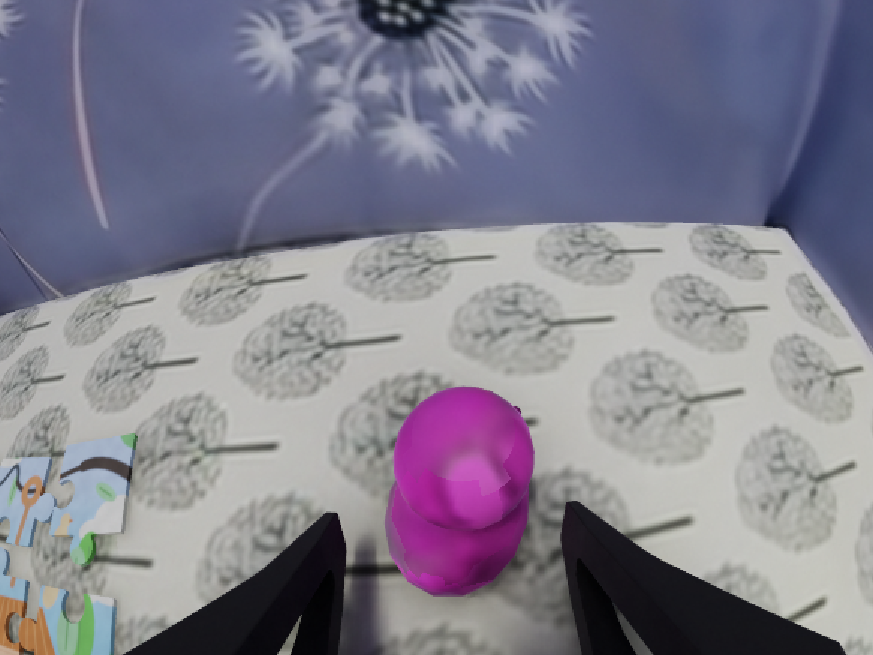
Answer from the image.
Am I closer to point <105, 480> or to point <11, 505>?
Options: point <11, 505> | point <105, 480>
point <105, 480>
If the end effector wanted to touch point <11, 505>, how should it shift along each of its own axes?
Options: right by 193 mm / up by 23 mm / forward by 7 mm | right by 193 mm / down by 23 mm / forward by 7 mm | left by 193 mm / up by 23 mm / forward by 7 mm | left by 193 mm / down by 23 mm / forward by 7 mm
left by 193 mm / down by 23 mm / forward by 7 mm
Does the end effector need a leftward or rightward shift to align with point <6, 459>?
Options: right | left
left
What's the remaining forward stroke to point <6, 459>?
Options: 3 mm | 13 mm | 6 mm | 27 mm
27 mm
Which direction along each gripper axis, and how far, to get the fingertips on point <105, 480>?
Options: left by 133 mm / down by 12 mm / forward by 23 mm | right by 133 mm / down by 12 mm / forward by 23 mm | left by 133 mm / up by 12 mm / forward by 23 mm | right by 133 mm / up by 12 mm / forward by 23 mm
left by 133 mm / down by 12 mm / forward by 23 mm
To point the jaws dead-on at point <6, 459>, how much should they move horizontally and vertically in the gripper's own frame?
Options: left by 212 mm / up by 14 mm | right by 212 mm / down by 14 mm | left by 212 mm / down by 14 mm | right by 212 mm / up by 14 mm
left by 212 mm / down by 14 mm
